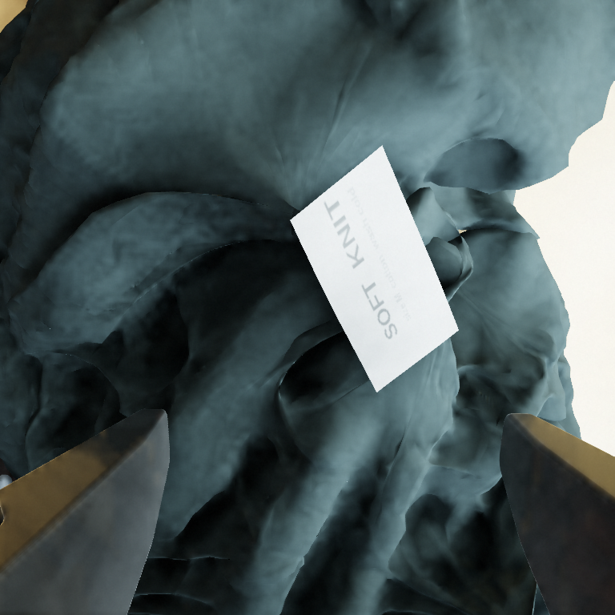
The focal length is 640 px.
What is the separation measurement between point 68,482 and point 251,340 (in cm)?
5.6

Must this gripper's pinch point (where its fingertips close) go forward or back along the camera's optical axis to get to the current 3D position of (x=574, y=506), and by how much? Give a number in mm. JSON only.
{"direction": "back", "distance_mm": 27}

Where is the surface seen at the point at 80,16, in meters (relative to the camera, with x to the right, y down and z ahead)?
(-0.044, -0.057, 0.124)

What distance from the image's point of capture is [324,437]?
0.125 meters

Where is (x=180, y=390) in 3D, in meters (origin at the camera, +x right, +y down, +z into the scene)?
(-0.026, 0.017, 0.131)

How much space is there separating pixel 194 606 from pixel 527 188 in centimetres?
18.8

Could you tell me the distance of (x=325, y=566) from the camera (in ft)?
0.464

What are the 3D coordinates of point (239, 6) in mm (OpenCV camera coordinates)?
(-12, -52, 111)

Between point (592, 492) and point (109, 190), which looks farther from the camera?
point (109, 190)

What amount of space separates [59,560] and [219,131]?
7.1 cm

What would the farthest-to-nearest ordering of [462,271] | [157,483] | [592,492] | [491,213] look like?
[491,213] → [462,271] → [157,483] → [592,492]

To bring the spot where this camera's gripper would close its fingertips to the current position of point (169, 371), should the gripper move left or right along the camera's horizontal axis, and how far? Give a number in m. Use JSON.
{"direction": "left", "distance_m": 0.035}

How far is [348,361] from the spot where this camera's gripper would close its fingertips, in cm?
2.1

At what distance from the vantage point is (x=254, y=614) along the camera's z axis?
5.14 inches

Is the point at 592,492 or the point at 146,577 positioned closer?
the point at 592,492

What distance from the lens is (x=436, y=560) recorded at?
15.1cm

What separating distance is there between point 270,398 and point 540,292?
0.077 metres

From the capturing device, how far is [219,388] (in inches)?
5.09

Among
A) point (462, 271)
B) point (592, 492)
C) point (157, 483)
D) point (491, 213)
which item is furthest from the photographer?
point (491, 213)

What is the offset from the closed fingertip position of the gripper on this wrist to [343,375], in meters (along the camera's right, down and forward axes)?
(0.003, -0.009, 0.018)

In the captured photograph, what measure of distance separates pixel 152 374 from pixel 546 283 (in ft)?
0.328

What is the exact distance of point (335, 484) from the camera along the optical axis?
5.06 inches

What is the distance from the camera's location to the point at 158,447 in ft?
0.332

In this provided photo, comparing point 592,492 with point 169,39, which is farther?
point 169,39

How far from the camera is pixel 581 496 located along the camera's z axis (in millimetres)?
81

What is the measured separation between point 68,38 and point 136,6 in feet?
0.058

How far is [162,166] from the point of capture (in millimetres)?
110
